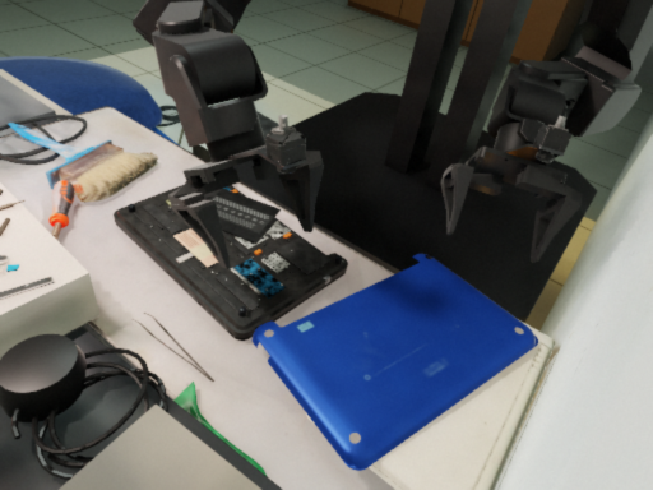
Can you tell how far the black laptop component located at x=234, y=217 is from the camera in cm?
Approx. 63.5 centimeters
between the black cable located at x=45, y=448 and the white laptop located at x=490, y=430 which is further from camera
The white laptop
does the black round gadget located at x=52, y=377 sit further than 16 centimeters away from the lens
Yep
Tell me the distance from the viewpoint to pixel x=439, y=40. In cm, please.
Approx. 79.1 centimeters
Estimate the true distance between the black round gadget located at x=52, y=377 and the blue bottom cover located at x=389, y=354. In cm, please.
Approx. 29.5 centimeters
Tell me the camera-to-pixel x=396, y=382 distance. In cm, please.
Approx. 45.1 centimeters
